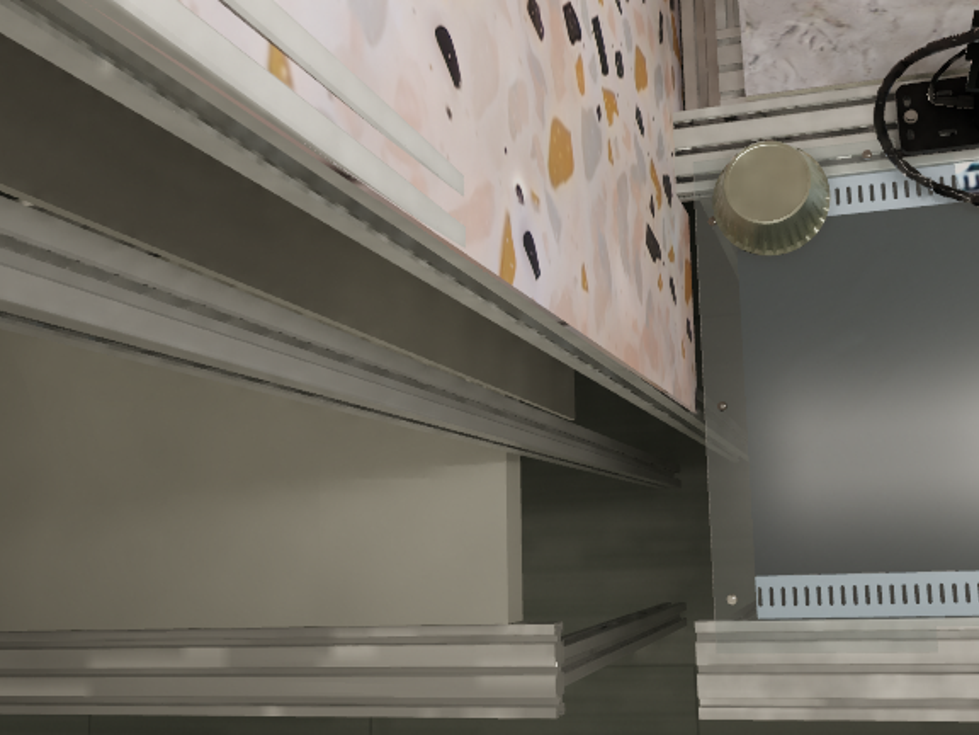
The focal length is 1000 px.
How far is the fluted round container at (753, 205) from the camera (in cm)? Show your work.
Real span: about 11.3 cm
Edges: (729, 240), (812, 157)
Apparent span = sqrt((812 - 729)^2 + (240 - 157)^2) = 117 px
Distance from the camera = focal length * real span / apparent span = 1000 * 11.3 / 117 = 96.6 cm
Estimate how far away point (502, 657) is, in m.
0.991
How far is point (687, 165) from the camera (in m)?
1.032
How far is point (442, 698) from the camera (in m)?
1.008
